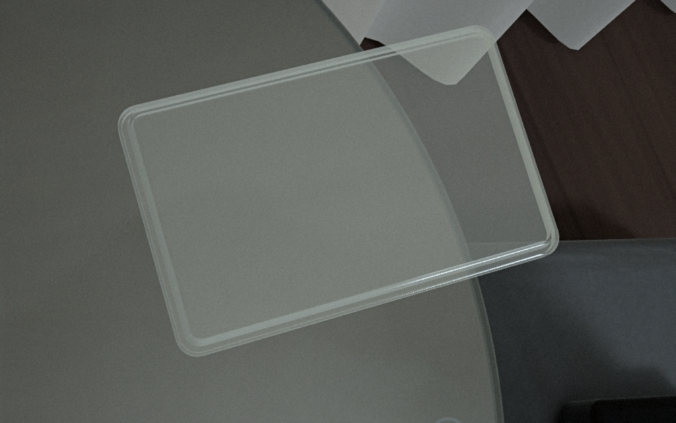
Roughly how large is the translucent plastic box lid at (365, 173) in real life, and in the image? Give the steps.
Actual span ≈ 17.2 cm
Endpoints: (147, 236), (524, 128)
Apparent span = √((524 - 147)² + (236 - 128)²) = 392 px
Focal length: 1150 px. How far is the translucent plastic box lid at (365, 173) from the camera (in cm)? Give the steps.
Depth = focal length · actual span / apparent span = 1150 · 17.2 / 392 = 50.5 cm
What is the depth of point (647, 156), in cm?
133.6
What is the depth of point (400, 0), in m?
1.146
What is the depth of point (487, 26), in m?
1.095
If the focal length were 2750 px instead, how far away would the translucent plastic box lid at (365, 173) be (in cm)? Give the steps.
Depth = focal length · actual span / apparent span = 2750 · 17.2 / 392 = 120.7 cm
